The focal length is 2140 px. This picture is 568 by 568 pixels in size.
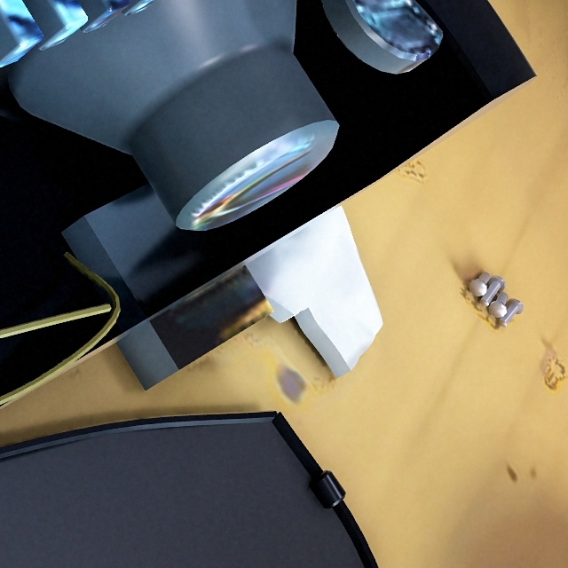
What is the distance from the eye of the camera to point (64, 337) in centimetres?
51.2

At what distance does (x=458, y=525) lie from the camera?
1.910 feet

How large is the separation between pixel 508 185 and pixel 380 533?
144 millimetres

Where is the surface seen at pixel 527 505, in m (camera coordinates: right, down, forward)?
(0.069, 0.063, 0.604)

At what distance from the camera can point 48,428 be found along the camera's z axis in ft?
1.653

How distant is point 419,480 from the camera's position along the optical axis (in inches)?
22.82

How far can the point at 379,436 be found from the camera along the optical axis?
57.6 centimetres

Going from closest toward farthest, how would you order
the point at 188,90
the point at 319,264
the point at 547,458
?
the point at 188,90 < the point at 319,264 < the point at 547,458

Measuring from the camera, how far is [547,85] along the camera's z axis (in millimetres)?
695

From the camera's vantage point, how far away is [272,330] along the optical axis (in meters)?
0.566

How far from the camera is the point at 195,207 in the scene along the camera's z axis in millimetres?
477

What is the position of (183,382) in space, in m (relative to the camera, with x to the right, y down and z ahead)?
(-0.025, 0.025, 0.538)

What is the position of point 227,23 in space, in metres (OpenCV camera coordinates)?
(-0.012, -0.057, 0.470)

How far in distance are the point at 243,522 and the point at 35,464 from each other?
0.060m

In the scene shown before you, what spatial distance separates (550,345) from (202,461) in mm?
158

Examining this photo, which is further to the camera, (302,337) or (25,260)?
(302,337)

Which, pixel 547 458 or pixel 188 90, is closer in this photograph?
pixel 188 90

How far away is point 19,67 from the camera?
1.568ft

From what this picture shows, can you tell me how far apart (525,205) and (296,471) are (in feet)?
0.518

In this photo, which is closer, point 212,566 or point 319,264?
point 212,566

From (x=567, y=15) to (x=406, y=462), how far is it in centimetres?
20.7

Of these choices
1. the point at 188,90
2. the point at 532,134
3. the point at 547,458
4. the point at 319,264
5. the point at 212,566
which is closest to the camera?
the point at 188,90

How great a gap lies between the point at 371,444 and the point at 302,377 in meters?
0.027
